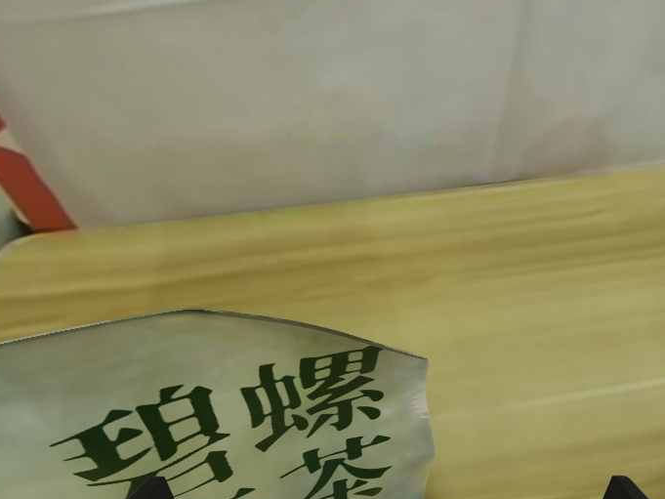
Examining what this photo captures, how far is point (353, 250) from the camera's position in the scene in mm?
363

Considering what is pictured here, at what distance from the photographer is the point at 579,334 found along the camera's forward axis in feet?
0.986

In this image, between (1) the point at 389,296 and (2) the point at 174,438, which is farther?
(1) the point at 389,296

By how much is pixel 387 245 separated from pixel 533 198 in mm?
131

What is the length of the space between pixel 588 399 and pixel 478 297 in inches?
3.64

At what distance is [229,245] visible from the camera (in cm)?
37.8

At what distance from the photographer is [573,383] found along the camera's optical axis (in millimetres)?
282

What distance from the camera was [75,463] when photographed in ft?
0.450

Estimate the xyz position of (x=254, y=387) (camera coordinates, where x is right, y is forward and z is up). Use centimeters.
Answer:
(-2.1, 14.2, -3.9)

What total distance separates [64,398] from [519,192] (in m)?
0.347

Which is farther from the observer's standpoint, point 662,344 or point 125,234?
point 125,234

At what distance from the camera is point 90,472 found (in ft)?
0.462

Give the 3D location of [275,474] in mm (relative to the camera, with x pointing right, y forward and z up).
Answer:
(-19, 177, -79)

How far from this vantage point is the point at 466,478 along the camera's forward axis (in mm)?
260

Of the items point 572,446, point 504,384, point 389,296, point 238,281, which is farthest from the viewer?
point 238,281

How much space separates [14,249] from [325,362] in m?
0.349

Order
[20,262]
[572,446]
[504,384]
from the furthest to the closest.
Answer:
[20,262]
[504,384]
[572,446]

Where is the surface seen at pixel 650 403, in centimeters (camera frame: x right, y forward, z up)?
(19.1, 26.9, -9.3)

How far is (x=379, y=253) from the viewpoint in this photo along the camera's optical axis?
359mm

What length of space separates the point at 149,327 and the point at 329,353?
4.7 centimetres

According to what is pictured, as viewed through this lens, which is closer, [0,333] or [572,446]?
[572,446]

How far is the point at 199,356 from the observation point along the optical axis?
0.129 metres
